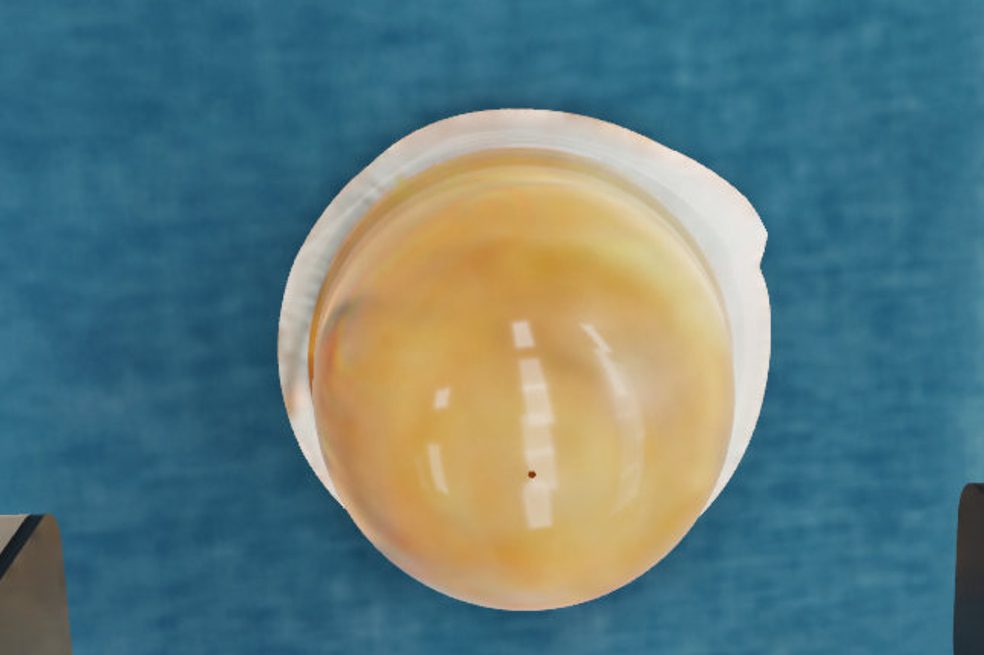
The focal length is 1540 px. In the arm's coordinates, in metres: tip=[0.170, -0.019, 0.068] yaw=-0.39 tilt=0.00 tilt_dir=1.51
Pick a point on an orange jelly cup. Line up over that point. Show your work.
Orange jelly cup: at (503, 361)
Going straight down, the gripper lands at: (499, 355)
Error right in the picture ≈ 0.001 m
Error up in the picture ≈ -0.001 m
Picture right, in the arm's axes = (cos(yaw), sin(yaw)) = (cos(-0.39), sin(-0.39)) = (0.925, -0.380)
Picture up, in the arm's axes = (-sin(yaw), cos(yaw)) = (0.380, 0.925)
Move = error right × picture right + error up × picture up = 0.001 × (0.925, -0.380) + (-0.001) × (0.380, 0.925) = (0.001, -0.001) m
Target = tip + move = (0.170, -0.019) + (0.001, -0.001) = (0.171, -0.020) m
Distance to move = √(0.001² + (-0.001)²) = 0.001 m
Lined up before the move (within 0.02 m)? 0.001 < 0.02, so yes
